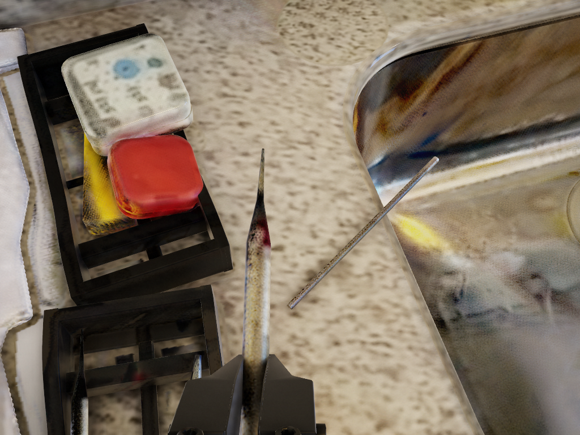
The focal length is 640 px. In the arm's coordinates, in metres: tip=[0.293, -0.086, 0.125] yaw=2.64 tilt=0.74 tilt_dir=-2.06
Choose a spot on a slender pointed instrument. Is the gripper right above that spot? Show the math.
Slender pointed instrument: pixel (77, 414)
Going straight down, the gripper lands: below the picture
Offset right in the picture ≈ -0.091 m
Offset up in the picture ≈ 0.010 m
Picture right, in the arm's axes = (cos(yaw), sin(yaw)) = (cos(2.64), sin(2.64)) = (-0.877, 0.481)
Picture up, in the arm's axes = (-sin(yaw), cos(yaw)) = (-0.481, -0.877)
Move = offset right × picture right + offset up × picture up = -0.091 × (-0.877, 0.481) + 0.010 × (-0.481, -0.877) = (0.075, -0.053) m
New position = tip + move = (0.293, -0.086) + (0.075, -0.053) = (0.368, -0.139) m
Length of the move = √(0.075² + (-0.053)²) = 0.092 m
Lined up (within 0.02 m)? 0.092 ≥ 0.02, so no
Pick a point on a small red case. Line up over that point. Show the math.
Small red case: pixel (163, 175)
Going straight down, the gripper lands: below the picture
Offset right in the picture ≈ -0.061 m
Offset up in the picture ≈ 0.139 m
Picture right, in the arm's axes = (cos(yaw), sin(yaw)) = (cos(2.64), sin(2.64)) = (-0.877, 0.481)
Picture up, in the arm's axes = (-sin(yaw), cos(yaw)) = (-0.481, -0.877)
Move = offset right × picture right + offset up × picture up = -0.061 × (-0.877, 0.481) + 0.139 × (-0.481, -0.877) = (-0.013, -0.151) m
New position = tip + move = (0.293, -0.086) + (-0.013, -0.151) = (0.280, -0.237) m
Length of the move = √((-0.013)² + (-0.151)²) = 0.152 m
Lined up to begin with (within 0.02 m)? 0.152 ≥ 0.02, so no
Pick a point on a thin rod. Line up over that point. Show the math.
Thin rod: pixel (384, 212)
Going straight down, the gripper lands: below the picture
Offset right in the picture ≈ 0.066 m
Offset up in the picture ≈ 0.131 m
Picture right, in the arm's axes = (cos(yaw), sin(yaw)) = (cos(2.64), sin(2.64)) = (-0.877, 0.481)
Picture up, in the arm's axes = (-sin(yaw), cos(yaw)) = (-0.481, -0.877)
Move = offset right × picture right + offset up × picture up = 0.066 × (-0.877, 0.481) + 0.131 × (-0.481, -0.877) = (-0.121, -0.083) m
New position = tip + move = (0.293, -0.086) + (-0.121, -0.083) = (0.172, -0.169) m
Length of the move = √((-0.121)² + (-0.083)²) = 0.147 m
Lined up to begin with (within 0.02 m)? 0.147 ≥ 0.02, so no
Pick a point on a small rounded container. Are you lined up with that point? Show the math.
Small rounded container: pixel (155, 103)
Going straight down, the gripper lands: below the picture
Offset right in the picture ≈ -0.067 m
Offset up in the picture ≈ 0.178 m
Picture right, in the arm's axes = (cos(yaw), sin(yaw)) = (cos(2.64), sin(2.64)) = (-0.877, 0.481)
Picture up, in the arm's axes = (-sin(yaw), cos(yaw)) = (-0.481, -0.877)
Move = offset right × picture right + offset up × picture up = -0.067 × (-0.877, 0.481) + 0.178 × (-0.481, -0.877) = (-0.027, -0.188) m
New position = tip + move = (0.293, -0.086) + (-0.027, -0.188) = (0.266, -0.274) m
Length of the move = √((-0.027)² + (-0.188)²) = 0.190 m
Lined up (within 0.02 m)? 0.190 ≥ 0.02, so no
